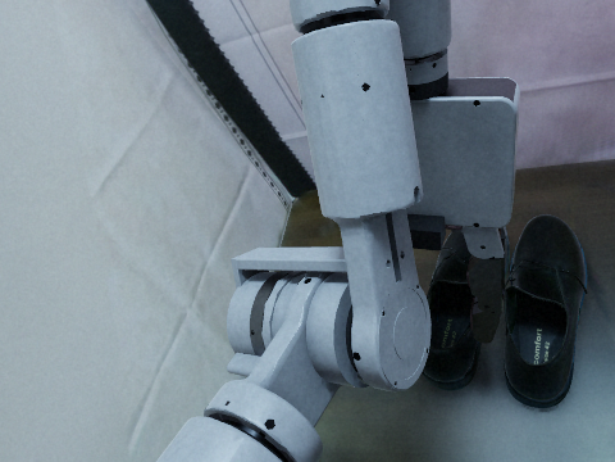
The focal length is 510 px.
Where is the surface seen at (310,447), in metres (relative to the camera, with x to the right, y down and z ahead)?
(0.002, 0.138, 0.329)

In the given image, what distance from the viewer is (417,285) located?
390 mm

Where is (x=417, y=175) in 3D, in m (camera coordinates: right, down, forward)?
(0.073, -0.037, 0.340)

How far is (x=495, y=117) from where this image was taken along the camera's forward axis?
386 millimetres

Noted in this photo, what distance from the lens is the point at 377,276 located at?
1.132ft

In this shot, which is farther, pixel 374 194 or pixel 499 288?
pixel 499 288

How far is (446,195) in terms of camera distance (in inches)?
17.65

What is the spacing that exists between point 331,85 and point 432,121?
0.12 m

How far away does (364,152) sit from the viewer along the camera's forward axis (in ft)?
1.05

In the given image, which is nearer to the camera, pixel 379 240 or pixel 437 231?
pixel 379 240

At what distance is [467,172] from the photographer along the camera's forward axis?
426mm

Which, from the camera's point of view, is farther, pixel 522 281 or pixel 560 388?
pixel 522 281

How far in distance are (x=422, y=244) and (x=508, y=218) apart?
0.08 metres

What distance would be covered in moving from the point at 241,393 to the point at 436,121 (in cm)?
25.2

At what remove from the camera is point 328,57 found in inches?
12.32

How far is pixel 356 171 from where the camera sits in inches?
12.76

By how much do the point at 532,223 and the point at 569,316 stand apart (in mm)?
164

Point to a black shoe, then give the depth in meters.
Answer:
[549, 240], 0.677 meters
